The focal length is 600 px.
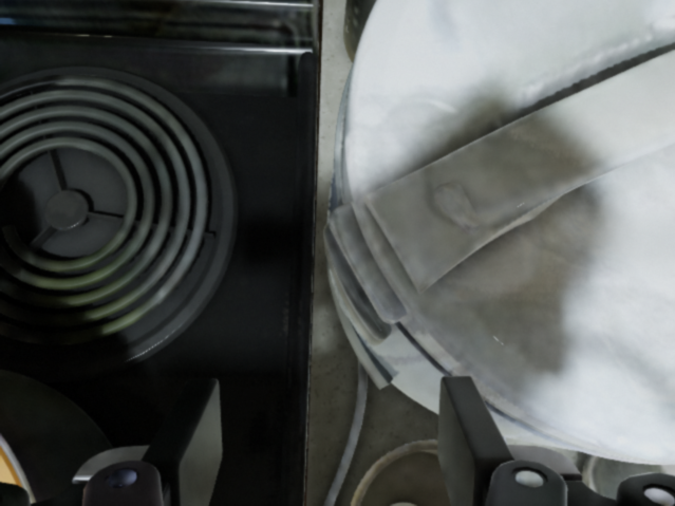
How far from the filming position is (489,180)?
21.1cm

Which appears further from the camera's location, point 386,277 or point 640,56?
point 640,56

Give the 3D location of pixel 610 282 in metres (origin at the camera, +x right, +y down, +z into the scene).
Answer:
(0.102, 0.011, 0.225)

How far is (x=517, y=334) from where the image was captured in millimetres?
220

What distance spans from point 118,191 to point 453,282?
0.29m

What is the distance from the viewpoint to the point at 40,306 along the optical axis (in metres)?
0.41

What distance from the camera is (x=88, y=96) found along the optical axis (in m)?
0.43

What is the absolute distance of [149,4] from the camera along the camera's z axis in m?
0.44

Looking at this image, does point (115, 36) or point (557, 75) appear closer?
point (557, 75)

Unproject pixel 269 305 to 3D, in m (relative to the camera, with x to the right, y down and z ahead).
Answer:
(-0.047, 0.037, 0.421)

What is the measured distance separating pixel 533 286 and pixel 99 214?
0.31 metres

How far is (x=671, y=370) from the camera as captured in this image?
0.22m

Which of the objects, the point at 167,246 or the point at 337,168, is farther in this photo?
the point at 167,246

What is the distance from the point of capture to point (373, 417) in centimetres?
44.3

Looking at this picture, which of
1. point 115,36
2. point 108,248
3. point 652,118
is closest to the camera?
point 652,118

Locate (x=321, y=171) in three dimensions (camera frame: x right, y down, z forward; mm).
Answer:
(-13, -66, 489)

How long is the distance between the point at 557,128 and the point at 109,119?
32.9 cm

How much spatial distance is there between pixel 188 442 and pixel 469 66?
0.622ft

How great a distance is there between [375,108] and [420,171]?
38mm

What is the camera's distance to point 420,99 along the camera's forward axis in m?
0.24

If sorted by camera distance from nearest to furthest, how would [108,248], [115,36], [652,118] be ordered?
[652,118] < [108,248] < [115,36]

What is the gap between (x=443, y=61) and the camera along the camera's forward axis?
0.24 m
